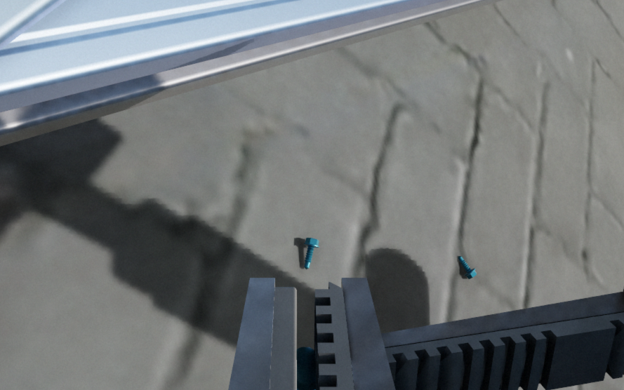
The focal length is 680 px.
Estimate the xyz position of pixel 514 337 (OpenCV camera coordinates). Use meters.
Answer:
(0.036, 0.025, 0.121)

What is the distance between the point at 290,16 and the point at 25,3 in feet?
0.517

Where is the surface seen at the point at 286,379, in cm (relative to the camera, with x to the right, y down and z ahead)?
(-0.3, 2.1, 7.8)

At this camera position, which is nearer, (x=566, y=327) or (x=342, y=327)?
(x=342, y=327)

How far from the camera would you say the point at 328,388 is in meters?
0.077

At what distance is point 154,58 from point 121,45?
0.015 meters

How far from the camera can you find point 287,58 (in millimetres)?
445

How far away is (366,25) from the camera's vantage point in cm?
49.1

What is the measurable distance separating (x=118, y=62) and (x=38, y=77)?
32 mm

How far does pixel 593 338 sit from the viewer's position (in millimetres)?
124

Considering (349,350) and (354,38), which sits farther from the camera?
(354,38)

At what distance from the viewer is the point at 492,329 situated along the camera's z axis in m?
0.123

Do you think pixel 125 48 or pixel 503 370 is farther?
pixel 125 48

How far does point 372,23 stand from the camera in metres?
0.497

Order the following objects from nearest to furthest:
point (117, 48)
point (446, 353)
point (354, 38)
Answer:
point (446, 353) → point (117, 48) → point (354, 38)

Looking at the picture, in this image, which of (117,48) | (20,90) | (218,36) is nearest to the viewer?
(20,90)

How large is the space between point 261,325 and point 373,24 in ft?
1.436

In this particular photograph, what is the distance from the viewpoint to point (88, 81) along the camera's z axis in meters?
0.255

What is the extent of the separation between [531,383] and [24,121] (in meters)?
0.245

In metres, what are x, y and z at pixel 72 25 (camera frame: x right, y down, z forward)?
(-0.084, -0.060, 0.239)

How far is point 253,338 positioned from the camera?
0.277ft

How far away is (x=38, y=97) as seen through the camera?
24.7 cm
